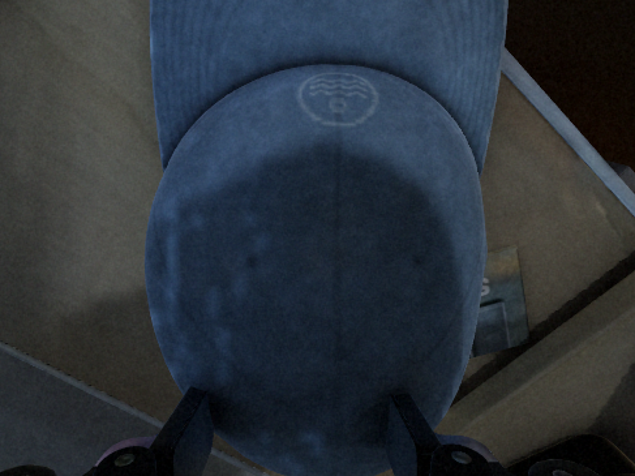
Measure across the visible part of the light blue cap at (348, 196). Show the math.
True span ≈ 12.0 cm
Opposite edges: (156, 192), (482, 199)
Span in the image = √((482 − 156)² + (199 − 192)²) = 326 px
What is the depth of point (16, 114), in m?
0.189
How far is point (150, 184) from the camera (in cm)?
20.5
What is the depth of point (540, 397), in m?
0.223
